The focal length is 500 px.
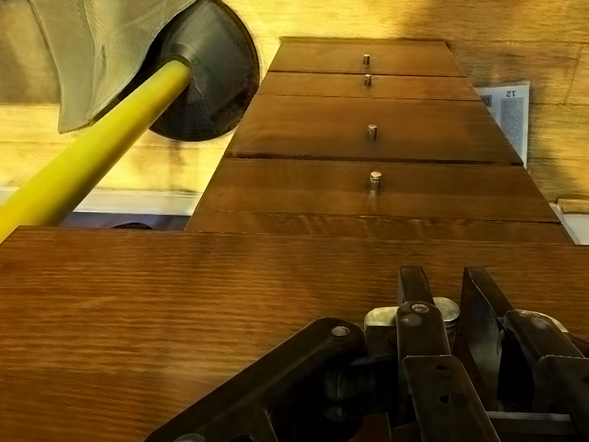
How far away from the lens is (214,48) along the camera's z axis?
1.105 meters

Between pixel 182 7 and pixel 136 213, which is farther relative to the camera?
pixel 136 213

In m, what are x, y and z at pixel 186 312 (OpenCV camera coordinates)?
(-0.038, 0.032, 0.178)

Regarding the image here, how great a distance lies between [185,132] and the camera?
1225 mm

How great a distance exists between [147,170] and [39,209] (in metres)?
0.744

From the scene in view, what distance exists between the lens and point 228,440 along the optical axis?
0.272 feet

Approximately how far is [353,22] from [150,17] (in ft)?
1.372

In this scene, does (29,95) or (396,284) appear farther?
(29,95)

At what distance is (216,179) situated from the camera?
1.785 ft

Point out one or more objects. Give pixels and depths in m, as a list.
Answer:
- drawer [356,59]: 0.953 m

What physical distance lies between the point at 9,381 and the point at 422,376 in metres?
0.127

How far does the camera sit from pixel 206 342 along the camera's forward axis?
0.165m

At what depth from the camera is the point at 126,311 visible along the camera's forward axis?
17.9 cm

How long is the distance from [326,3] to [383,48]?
0.525 ft

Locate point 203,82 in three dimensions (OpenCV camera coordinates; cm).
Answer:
(-20.2, -30.9, 113.4)

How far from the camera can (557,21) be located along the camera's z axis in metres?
1.037

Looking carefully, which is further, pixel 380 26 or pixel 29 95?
pixel 29 95

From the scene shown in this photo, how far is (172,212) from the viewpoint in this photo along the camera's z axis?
128.9 centimetres
